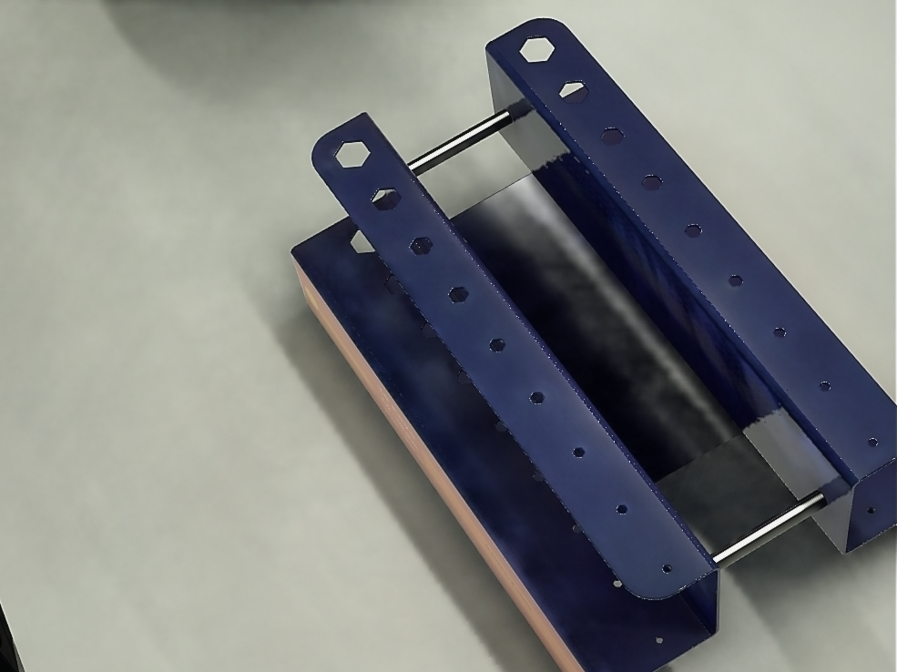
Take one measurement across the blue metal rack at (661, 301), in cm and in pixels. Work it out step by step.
Actual span ≈ 12.5 cm
Opposite edges: (421, 468), (752, 238)
Apparent span = √((752 − 421)² + (468 − 238)²) = 403 px
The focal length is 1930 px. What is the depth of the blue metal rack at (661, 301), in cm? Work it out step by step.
Distance = focal length × actual span / apparent span = 1930 × 12.5 / 403 = 59.9 cm
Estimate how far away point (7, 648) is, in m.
1.507
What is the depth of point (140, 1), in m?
0.753
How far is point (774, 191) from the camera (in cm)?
66.6
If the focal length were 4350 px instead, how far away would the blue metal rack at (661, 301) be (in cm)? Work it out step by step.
Distance = focal length × actual span / apparent span = 4350 × 12.5 / 403 = 134.9 cm
